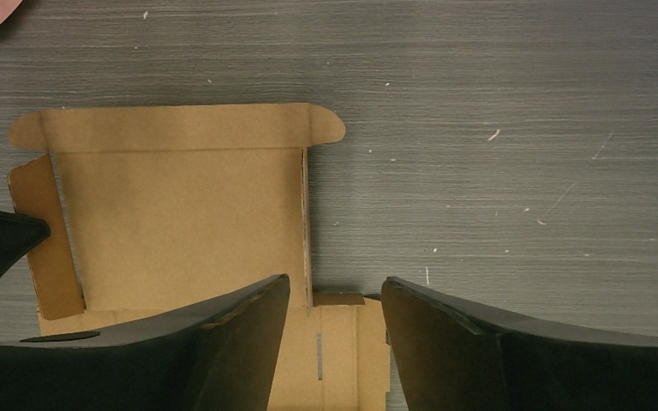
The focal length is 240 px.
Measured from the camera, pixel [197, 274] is 19.1 centimeters away.
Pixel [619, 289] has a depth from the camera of 21.6 centimeters.
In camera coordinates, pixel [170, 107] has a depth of 16.8 centimeters.
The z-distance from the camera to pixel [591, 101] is 19.9 centimeters.
